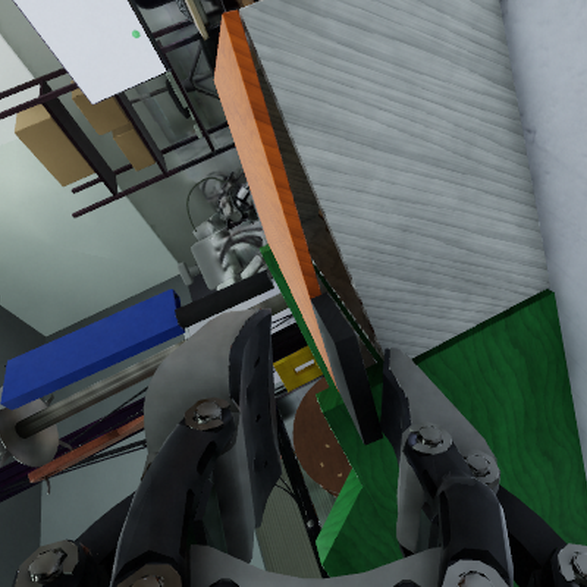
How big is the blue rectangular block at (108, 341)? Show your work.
Physical size ≈ 16.9 cm
Edge pixels: (3, 388), (174, 312)
Size in pixels = √((174 − 3)² + (388 − 312)²) = 187 px
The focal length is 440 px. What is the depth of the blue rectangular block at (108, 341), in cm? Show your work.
Distance from the camera = focal length × physical size ÷ size in pixels = 440 × 16.9 ÷ 187 = 39.8 cm
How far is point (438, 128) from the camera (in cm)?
12.9
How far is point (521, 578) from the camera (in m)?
0.08
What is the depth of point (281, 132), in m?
0.31
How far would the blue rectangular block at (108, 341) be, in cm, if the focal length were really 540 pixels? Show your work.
Distance from the camera = focal length × physical size ÷ size in pixels = 540 × 16.9 ÷ 187 = 48.8 cm
